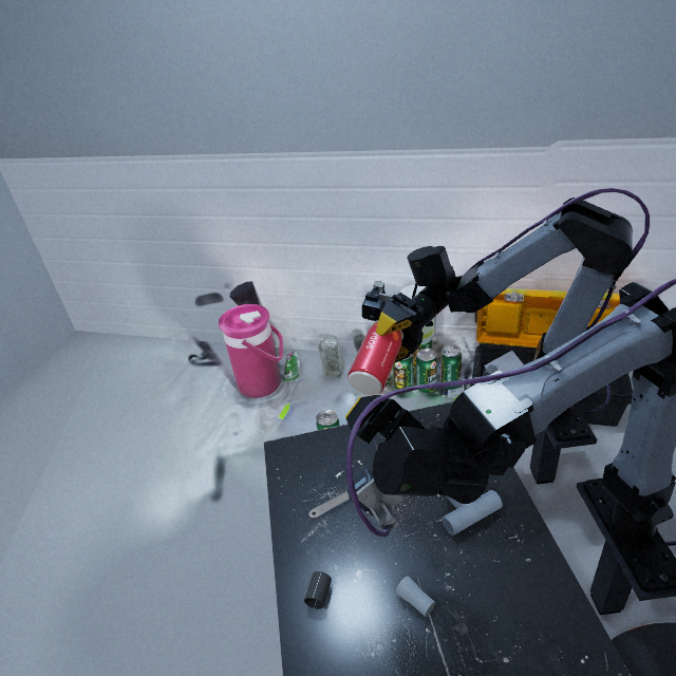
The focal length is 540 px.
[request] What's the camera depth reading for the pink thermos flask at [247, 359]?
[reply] 147.6cm
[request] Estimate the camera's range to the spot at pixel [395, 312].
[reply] 96.9cm
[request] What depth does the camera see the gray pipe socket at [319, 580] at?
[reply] 83.1cm
